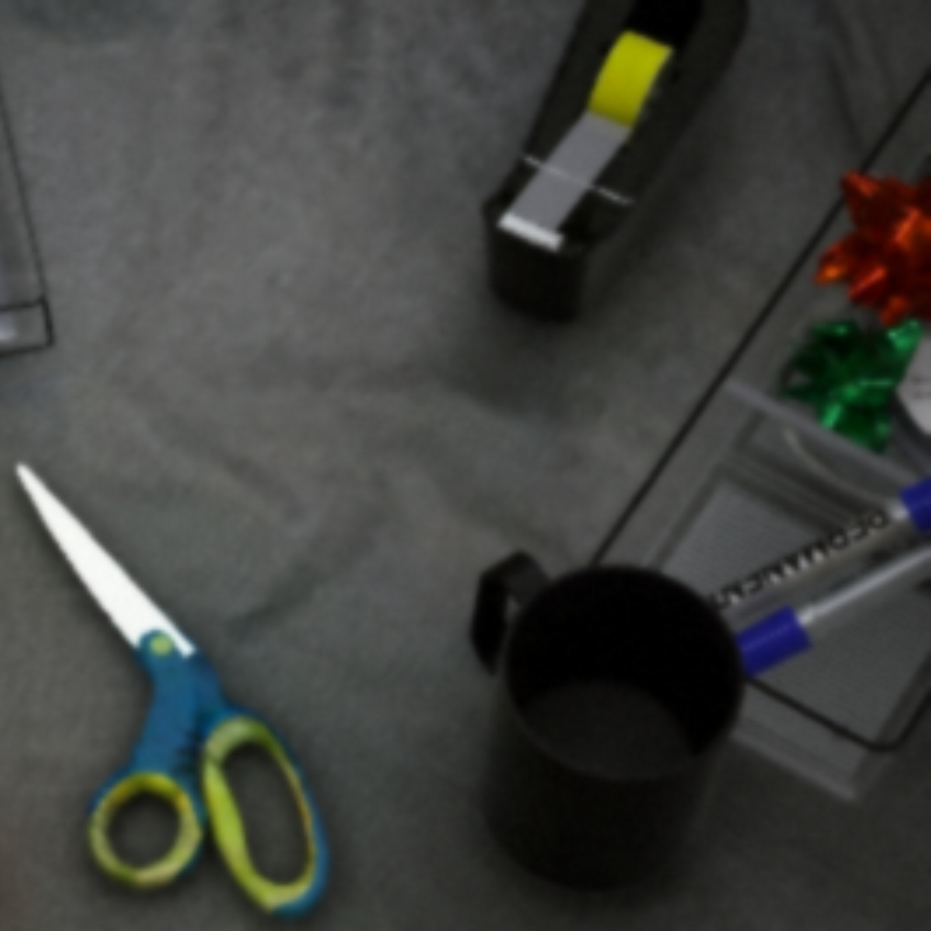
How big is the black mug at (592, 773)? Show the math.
Physical size ≈ 12.0 cm
Opposite edges: (578, 892), (619, 564)
Apparent size = √((619 − 578)² + (892 − 564)²) = 331 px
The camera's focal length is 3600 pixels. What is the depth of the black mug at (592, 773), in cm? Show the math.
Distance = focal length × physical size / apparent size = 3600 × 12.0 / 331 = 130.5 cm
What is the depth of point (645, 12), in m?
1.427
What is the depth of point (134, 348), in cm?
140.6
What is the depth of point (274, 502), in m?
1.370
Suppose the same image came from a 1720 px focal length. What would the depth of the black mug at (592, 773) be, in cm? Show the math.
Distance = focal length × physical size / apparent size = 1720 × 12.0 / 331 = 62.4 cm
